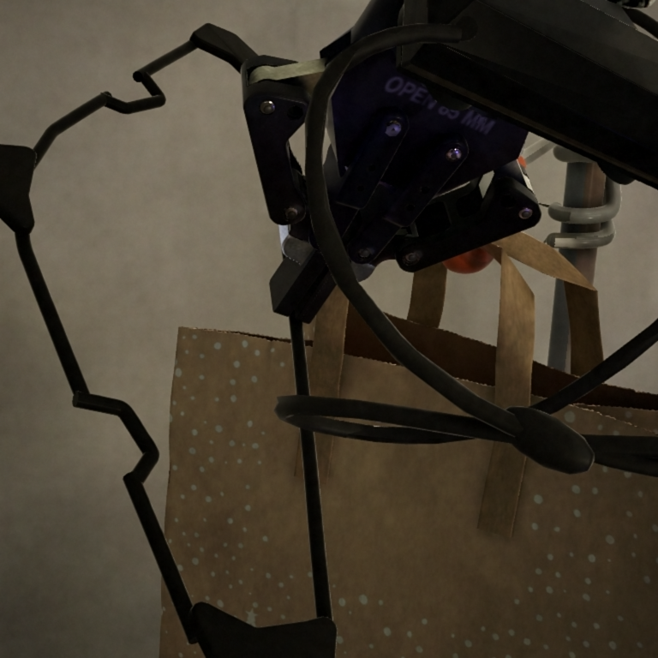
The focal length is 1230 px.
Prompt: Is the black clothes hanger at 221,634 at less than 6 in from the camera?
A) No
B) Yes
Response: A) No

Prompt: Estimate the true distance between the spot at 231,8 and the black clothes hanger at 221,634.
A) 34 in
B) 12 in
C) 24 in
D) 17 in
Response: C) 24 in

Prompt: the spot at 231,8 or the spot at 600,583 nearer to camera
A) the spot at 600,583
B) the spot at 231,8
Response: A) the spot at 600,583

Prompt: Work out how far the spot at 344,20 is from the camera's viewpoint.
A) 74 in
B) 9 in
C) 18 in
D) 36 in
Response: D) 36 in

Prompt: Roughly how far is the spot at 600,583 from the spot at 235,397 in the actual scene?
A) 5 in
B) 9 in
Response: B) 9 in

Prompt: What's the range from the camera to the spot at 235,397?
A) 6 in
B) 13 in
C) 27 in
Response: C) 27 in

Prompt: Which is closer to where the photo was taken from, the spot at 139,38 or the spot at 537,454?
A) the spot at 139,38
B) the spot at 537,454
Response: B) the spot at 537,454

